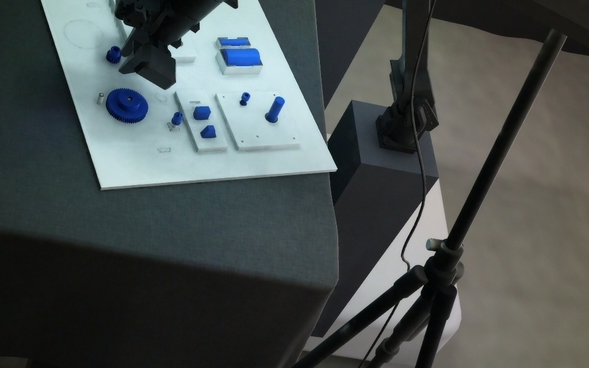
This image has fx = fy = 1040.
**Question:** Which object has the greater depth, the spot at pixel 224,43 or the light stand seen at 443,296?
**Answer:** the spot at pixel 224,43

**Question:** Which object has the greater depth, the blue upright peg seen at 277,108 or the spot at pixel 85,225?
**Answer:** the blue upright peg seen at 277,108

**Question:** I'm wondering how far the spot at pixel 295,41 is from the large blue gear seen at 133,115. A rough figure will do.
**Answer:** ~0.4 m

